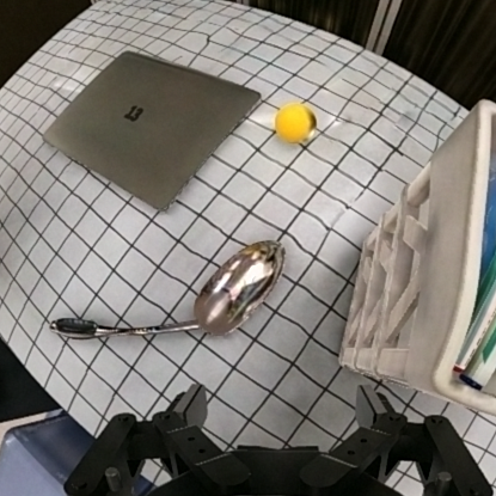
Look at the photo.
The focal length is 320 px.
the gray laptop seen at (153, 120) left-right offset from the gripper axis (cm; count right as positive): -18.2
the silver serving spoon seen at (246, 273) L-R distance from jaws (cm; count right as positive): -4.1
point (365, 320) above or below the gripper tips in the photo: above
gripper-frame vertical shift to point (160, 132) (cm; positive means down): -24.8
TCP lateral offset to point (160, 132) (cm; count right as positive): -16.6
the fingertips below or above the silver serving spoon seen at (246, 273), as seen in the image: below
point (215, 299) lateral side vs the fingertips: left
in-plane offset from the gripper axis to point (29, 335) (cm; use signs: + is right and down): (-34.3, 1.8)
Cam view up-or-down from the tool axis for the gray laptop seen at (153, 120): up
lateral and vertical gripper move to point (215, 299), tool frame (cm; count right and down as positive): (-7.5, -3.2)
